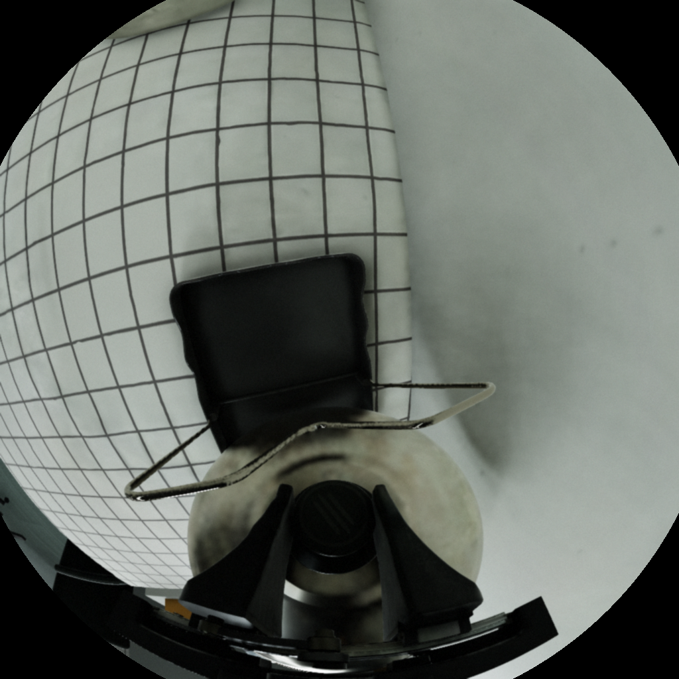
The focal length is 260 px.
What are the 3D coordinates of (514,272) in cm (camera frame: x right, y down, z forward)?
(9.4, -3.6, 11.6)

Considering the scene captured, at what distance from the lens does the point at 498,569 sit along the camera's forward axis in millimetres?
138

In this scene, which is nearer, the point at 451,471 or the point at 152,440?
the point at 451,471

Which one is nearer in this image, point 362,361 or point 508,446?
point 508,446

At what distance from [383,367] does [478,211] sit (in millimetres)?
160

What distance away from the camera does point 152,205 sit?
0.139m

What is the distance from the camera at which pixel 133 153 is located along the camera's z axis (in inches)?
4.64

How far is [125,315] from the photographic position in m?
0.156

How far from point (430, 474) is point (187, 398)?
194mm

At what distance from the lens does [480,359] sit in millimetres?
158

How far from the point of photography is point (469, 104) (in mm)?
97

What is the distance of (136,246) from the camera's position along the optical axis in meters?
0.144

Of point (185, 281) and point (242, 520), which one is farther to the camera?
point (185, 281)

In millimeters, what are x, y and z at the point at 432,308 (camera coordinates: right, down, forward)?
(74, -25, 199)

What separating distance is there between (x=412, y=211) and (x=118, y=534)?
0.542 meters

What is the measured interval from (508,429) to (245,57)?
343 mm

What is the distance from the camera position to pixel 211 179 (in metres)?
0.147

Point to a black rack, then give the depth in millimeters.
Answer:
(288, 321), 198 millimeters
